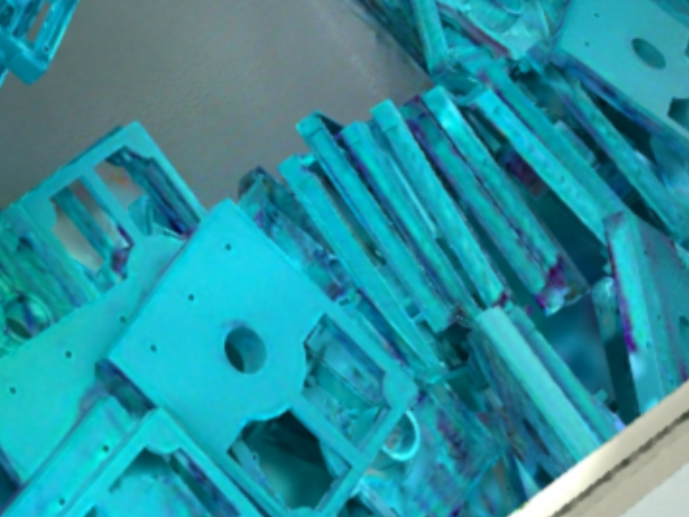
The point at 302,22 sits 1.65 m from the camera.
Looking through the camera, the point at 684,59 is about 1.68 m away.
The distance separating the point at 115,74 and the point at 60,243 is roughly 0.16 m.
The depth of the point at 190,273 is 1.40 m.
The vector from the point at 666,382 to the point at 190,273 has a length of 0.23 m.
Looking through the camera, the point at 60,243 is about 1.41 m away.
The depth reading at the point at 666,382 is 1.52 m.
